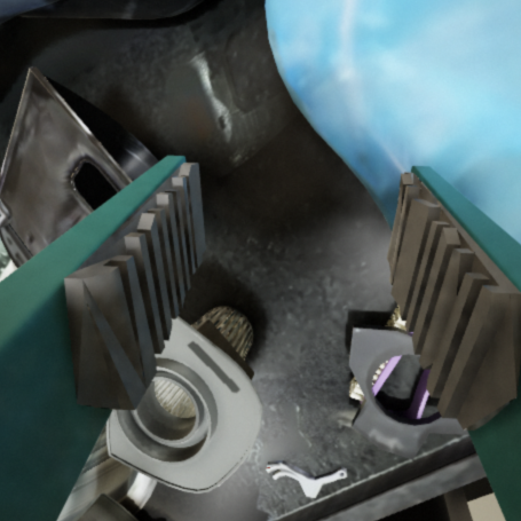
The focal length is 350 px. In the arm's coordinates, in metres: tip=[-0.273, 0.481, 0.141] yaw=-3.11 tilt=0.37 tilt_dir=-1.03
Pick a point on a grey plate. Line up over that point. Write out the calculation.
Grey plate: pixel (397, 436)
Going straight down, the gripper lands at: (339, 178)
Error right in the image ≈ 0.054 m
Error up in the image ≈ -0.178 m
Image right, in the arm's axes = (cos(yaw), sin(yaw)) = (cos(-3.11), sin(-3.11)) = (-1.000, -0.032)
Image up, in the arm's axes = (-sin(yaw), cos(yaw)) = (0.032, -1.000)
Move = error right × image right + error up × image up = 0.054 × (-1.000, -0.032) + (-0.178) × (0.032, -1.000) = (-0.060, 0.176) m
Target = tip + move = (-0.273, 0.481) + (-0.060, 0.176) = (-0.333, 0.657) m
Distance to move = √((-0.060)² + 0.176²) = 0.186 m
Already lined up (within 0.02 m)? 0.186 ≥ 0.02, so no
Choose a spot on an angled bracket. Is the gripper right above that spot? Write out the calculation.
Angled bracket: pixel (292, 472)
Going straight down, the gripper lands at: (339, 178)
Error right in the image ≈ -0.022 m
Error up in the image ≈ -0.249 m
Image right, in the arm's axes = (cos(yaw), sin(yaw)) = (cos(-3.11), sin(-3.11)) = (-1.000, -0.032)
Image up, in the arm's axes = (-sin(yaw), cos(yaw)) = (0.032, -1.000)
Move = error right × image right + error up × image up = -0.022 × (-1.000, -0.032) + (-0.249) × (0.032, -1.000) = (0.014, 0.250) m
Target = tip + move = (-0.273, 0.481) + (0.014, 0.250) = (-0.259, 0.731) m
Distance to move = √(0.014² + 0.250²) = 0.250 m
Lined up (within 0.02 m)? 0.250 ≥ 0.02, so no
